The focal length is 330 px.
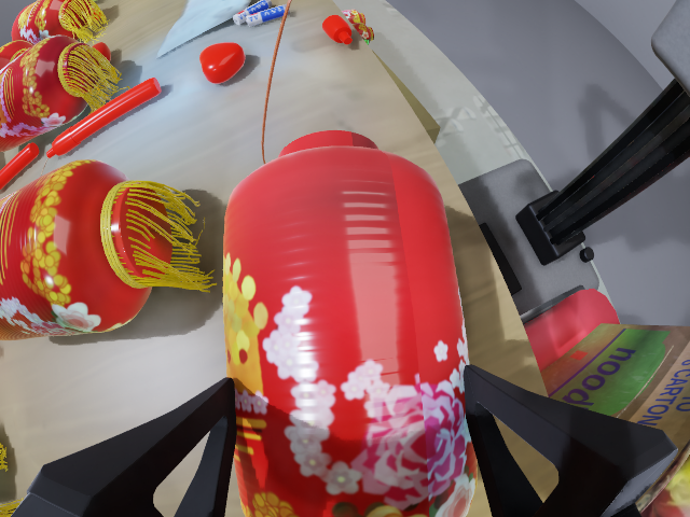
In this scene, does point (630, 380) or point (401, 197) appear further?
point (630, 380)

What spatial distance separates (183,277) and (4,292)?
0.118m

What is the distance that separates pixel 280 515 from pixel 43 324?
0.166 meters

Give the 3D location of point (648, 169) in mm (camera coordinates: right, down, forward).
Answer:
(490, -144, 350)

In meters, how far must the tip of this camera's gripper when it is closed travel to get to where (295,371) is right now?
0.027

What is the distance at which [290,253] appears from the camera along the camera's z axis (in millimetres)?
103

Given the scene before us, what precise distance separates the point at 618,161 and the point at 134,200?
67.2 cm

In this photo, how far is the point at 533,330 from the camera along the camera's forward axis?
1.660 ft

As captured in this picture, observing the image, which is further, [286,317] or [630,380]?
[630,380]

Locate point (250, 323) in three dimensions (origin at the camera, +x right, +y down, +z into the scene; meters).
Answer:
(-0.032, 0.022, 0.104)

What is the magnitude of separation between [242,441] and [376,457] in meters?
0.049

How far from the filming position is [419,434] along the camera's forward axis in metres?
0.089

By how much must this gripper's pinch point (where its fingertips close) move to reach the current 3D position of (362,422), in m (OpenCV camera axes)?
(0.003, 0.001, -0.023)

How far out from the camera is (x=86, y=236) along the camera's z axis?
0.127m

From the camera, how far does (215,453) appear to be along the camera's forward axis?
0.286ft

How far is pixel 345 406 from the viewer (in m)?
0.088

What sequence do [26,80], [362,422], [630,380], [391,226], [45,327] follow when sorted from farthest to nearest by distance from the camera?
[630,380] → [26,80] → [45,327] → [391,226] → [362,422]

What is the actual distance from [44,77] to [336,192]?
1.125 ft

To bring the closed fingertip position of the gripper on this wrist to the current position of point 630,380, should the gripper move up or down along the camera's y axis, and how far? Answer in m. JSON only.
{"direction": "down", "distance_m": 0.095}

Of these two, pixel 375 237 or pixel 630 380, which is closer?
pixel 375 237

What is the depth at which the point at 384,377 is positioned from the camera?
0.299 ft

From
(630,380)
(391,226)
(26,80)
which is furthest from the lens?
(630,380)

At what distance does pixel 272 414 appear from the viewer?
0.305 ft

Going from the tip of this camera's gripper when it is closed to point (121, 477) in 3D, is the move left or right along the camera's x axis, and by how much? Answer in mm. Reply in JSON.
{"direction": "left", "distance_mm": 44}

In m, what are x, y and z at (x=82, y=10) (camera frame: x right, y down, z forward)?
(-0.417, -0.394, 0.285)

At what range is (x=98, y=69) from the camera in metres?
0.236

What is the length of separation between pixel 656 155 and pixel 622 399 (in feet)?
1.267
